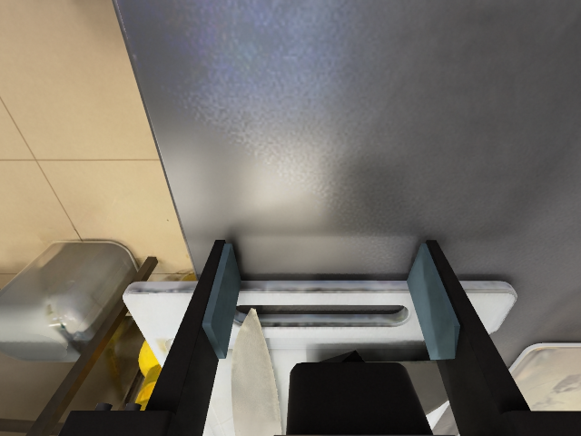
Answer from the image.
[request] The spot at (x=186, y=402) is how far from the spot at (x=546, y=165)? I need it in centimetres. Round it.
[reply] 15 centimetres
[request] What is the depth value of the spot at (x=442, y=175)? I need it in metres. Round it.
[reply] 0.11 metres
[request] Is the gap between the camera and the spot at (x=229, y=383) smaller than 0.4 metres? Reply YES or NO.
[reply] YES
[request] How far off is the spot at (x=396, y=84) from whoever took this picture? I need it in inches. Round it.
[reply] 4 inches
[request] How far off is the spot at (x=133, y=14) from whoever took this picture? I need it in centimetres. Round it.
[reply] 9 centimetres
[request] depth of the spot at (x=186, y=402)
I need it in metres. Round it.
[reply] 0.09 metres
